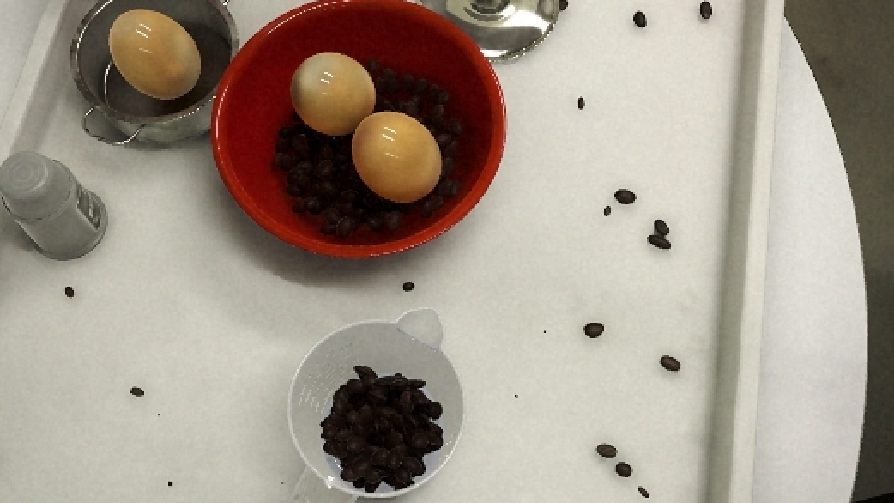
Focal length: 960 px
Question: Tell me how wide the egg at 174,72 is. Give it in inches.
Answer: I'd estimate 2.3 inches.

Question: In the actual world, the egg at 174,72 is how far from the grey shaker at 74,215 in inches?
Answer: Straight line: 3.9 inches.

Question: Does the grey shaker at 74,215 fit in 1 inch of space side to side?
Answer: no

